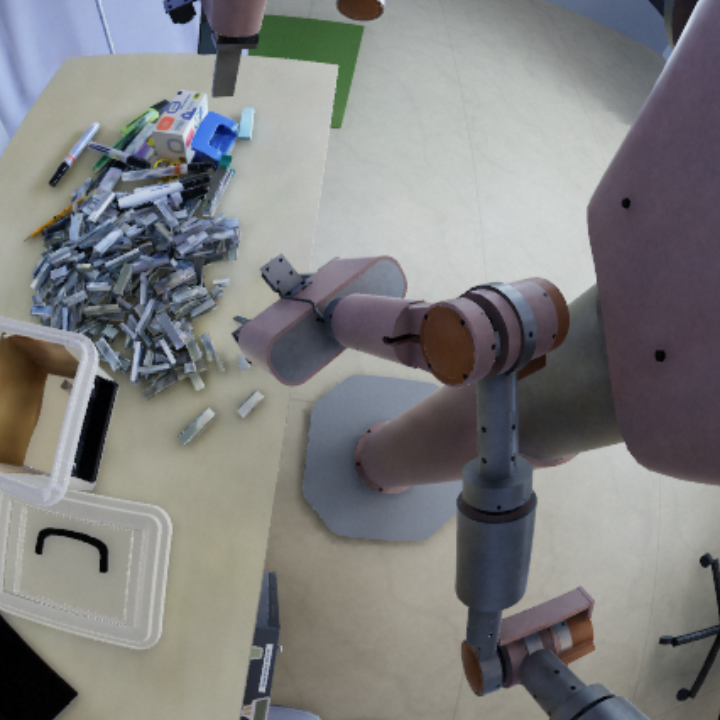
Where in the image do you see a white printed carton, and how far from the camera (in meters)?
[173,124], 0.554 meters

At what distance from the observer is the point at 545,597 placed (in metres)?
1.256

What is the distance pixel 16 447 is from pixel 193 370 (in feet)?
0.818

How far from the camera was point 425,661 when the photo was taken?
1.136 meters

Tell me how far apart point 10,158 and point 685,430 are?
95.8 centimetres

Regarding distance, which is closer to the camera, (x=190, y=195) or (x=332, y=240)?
(x=190, y=195)

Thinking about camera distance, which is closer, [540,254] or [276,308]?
[276,308]

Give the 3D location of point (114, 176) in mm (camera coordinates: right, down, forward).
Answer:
(-371, -280, 573)

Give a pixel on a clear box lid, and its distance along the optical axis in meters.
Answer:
(75, 560), 0.421 meters

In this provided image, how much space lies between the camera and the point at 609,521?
1372 mm

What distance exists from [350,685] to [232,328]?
1130 mm

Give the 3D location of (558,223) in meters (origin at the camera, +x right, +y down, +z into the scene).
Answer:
(0.853, -0.549, 1.719)

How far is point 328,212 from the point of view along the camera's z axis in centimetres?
152.0

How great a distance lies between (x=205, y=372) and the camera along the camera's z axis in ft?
1.738

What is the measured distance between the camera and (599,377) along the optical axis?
0.343m

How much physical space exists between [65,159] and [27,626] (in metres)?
0.701

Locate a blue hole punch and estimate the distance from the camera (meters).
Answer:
(208, 147), 0.590 meters

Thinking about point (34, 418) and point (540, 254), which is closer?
point (34, 418)

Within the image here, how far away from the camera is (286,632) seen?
109.6cm

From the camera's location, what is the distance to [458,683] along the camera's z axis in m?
1.129
